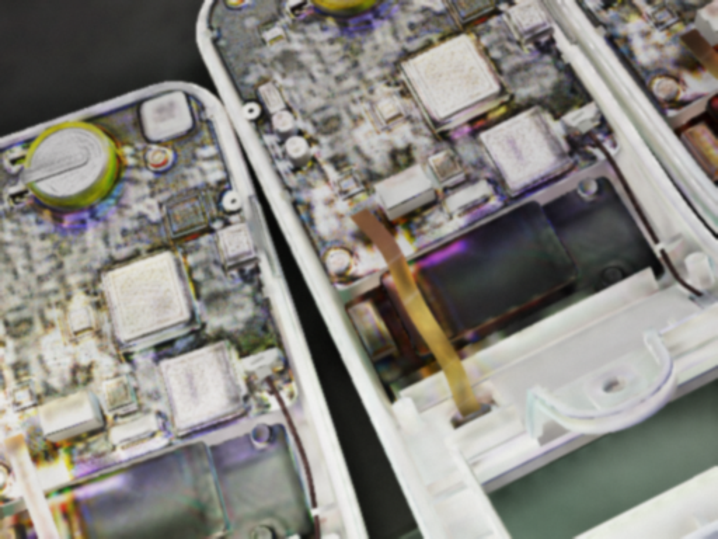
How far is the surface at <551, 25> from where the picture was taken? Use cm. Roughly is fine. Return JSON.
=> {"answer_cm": 24}
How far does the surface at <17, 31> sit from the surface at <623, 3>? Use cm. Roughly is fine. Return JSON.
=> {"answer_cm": 15}
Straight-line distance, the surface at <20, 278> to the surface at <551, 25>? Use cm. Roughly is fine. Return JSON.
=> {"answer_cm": 13}
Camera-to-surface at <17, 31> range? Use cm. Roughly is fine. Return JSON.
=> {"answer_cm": 28}
